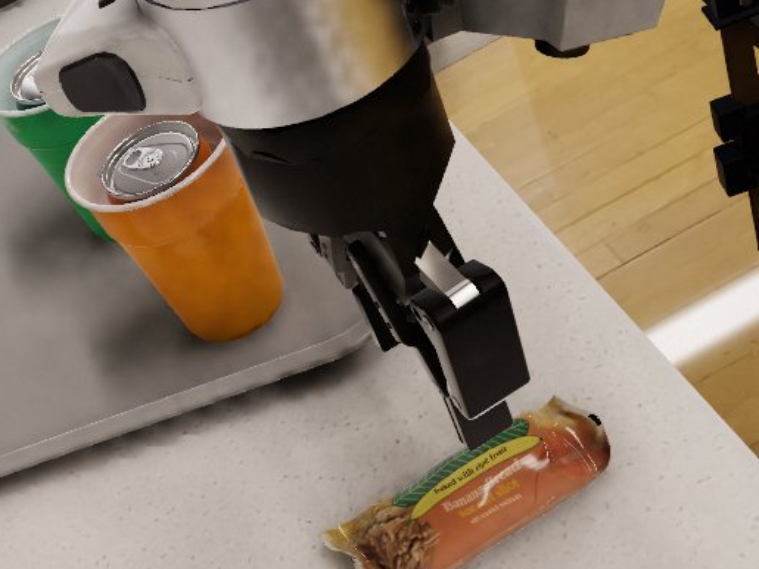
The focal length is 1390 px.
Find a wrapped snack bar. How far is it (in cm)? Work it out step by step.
Position in the image: (551, 440)
Edge pixels: (447, 458), (498, 543)
Size in pixels = sqrt((498 - 447)^2 + (543 - 458)^2) = 99 px
Actual size: about 4.3 cm
Distance from the camera = focal length * actual size / size in pixels = 1390 * 4.3 / 99 = 60.4 cm
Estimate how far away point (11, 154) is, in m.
0.960
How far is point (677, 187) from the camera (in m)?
1.941
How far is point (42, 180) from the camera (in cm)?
92.4
